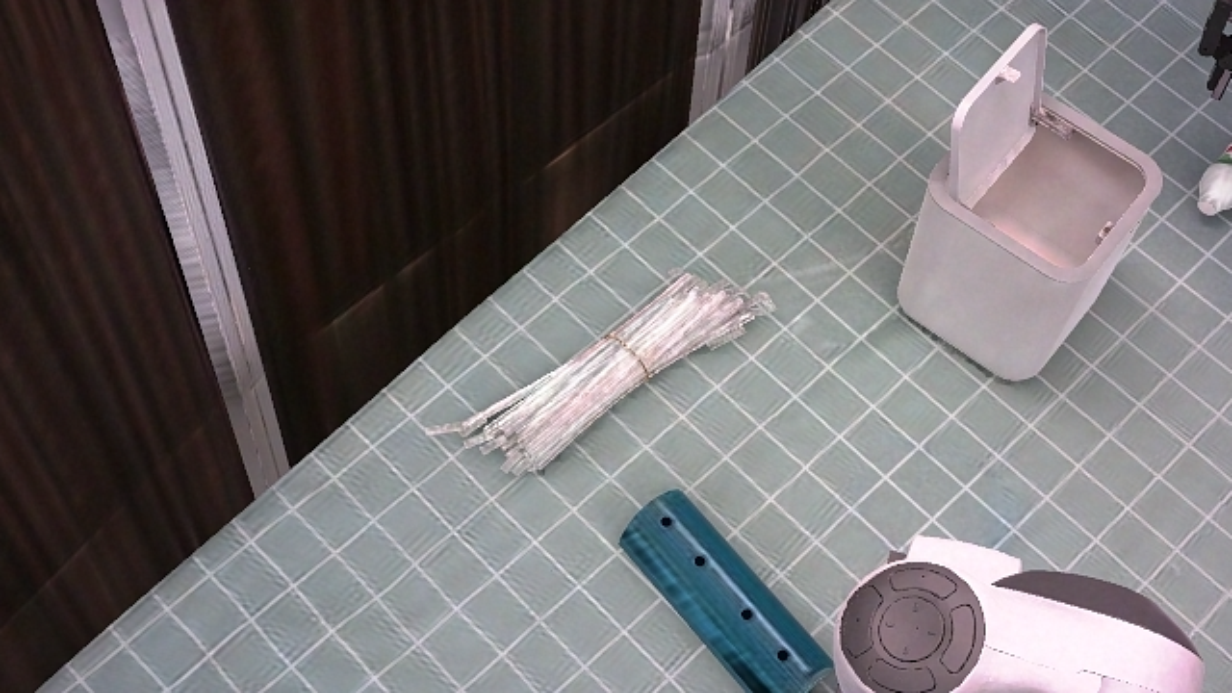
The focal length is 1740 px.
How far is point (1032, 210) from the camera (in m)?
1.417
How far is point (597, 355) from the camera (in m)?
1.348
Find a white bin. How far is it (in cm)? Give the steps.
Position in the image: (1036, 199)
Edge pixels: (937, 336), (1083, 117)
Size in the image = √((1083 - 937)² + (336 - 117)²) = 263 px
Real size ≈ 20.3 cm
Distance = focal length × real size / size in the image = 1740 × 20.3 / 263 = 134.3 cm
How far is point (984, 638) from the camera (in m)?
0.819
